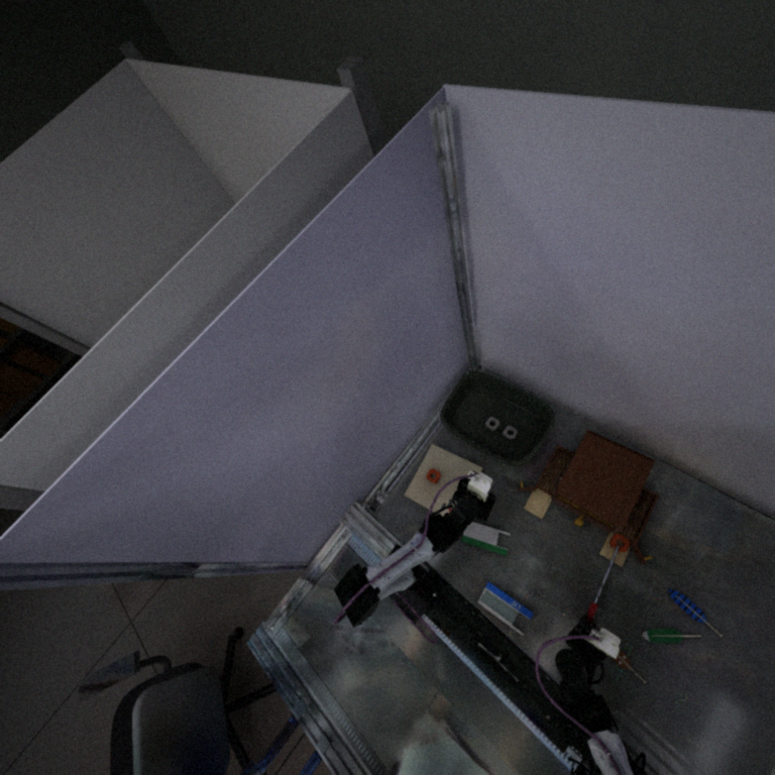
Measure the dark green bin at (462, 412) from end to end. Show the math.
Actual size ≈ 35.0 cm
Opposite edges: (450, 395), (544, 442)
Size in the image = √((544 − 450)² + (442 − 395)²) = 105 px
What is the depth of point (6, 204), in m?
1.27
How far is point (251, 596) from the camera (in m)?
2.05
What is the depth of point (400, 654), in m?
1.09
